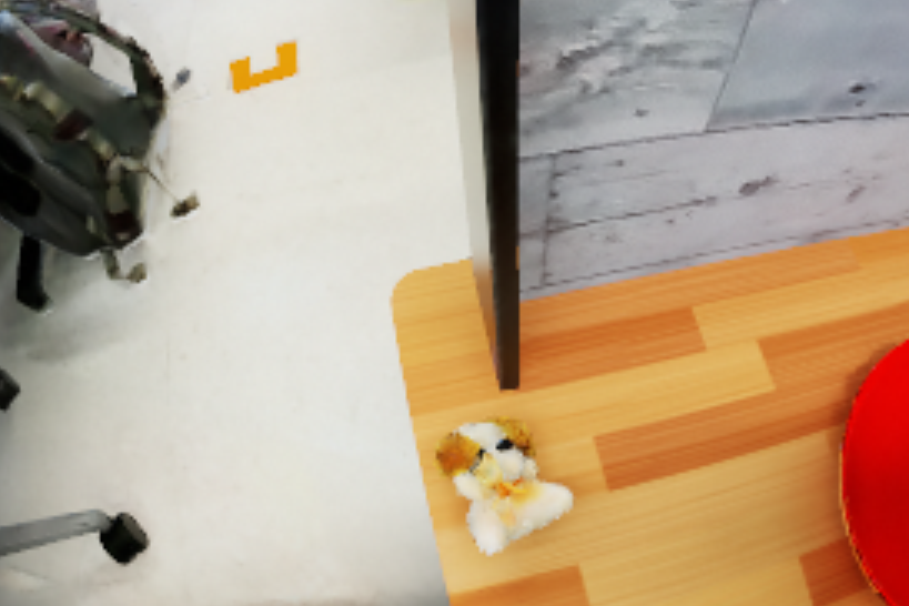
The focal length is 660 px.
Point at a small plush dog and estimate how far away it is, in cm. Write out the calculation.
Location: (487, 451)
Edge pixels: (471, 423), (531, 532)
Span in the image = sqrt((531 - 471)^2 + (532 - 423)^2) = 124 px
Physical span: about 5.8 cm
Distance = focal length * physical span / span in the image = 660 * 5.8 / 124 = 30.9 cm
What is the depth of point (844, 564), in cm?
30.6
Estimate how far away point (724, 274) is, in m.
0.37
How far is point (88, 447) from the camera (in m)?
0.87
